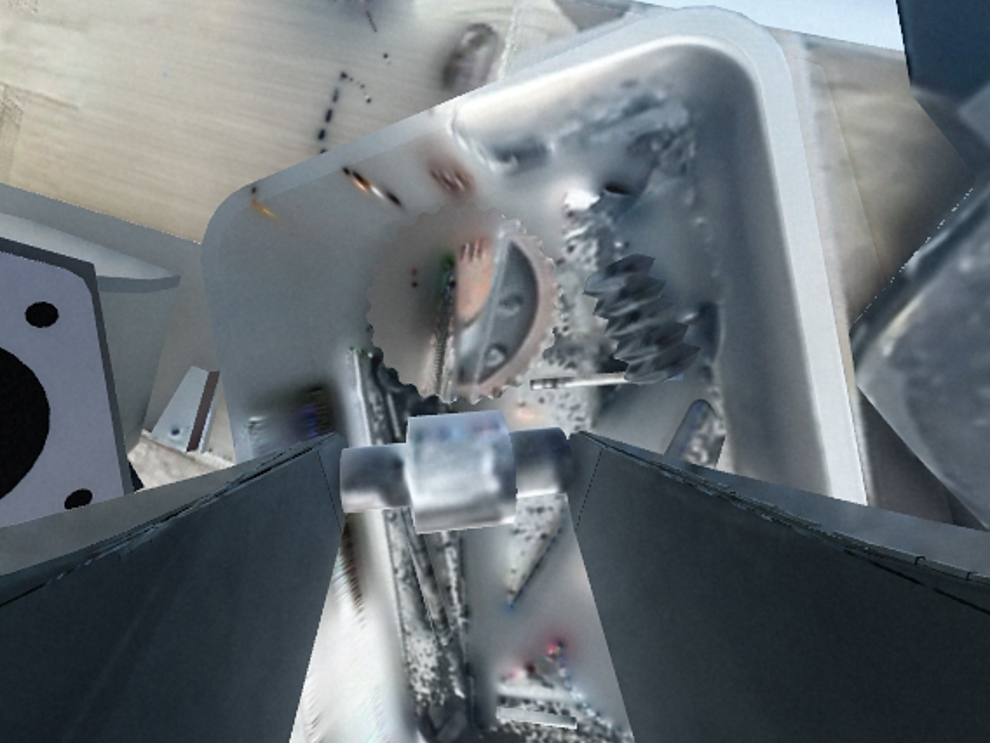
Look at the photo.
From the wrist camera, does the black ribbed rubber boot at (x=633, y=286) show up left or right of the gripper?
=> Right
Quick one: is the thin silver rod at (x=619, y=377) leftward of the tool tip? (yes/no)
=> No
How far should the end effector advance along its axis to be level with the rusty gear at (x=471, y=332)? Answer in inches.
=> 3.6 in
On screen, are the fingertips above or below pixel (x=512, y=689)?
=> Above
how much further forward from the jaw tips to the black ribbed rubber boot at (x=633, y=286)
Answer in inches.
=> 3.1 in
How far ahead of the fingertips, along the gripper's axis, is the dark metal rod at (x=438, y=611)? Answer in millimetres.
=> 28 mm
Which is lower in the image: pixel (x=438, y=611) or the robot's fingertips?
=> Pixel (x=438, y=611)
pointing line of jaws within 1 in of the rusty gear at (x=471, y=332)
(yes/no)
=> No
